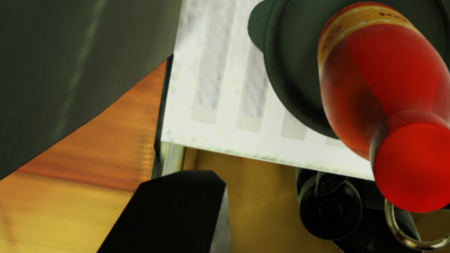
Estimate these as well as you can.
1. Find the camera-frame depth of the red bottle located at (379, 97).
14.7 centimeters
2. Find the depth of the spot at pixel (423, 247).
29.3 centimeters
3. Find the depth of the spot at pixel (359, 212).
33.8 centimeters
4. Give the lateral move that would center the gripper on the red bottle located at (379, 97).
right 0.8 centimeters
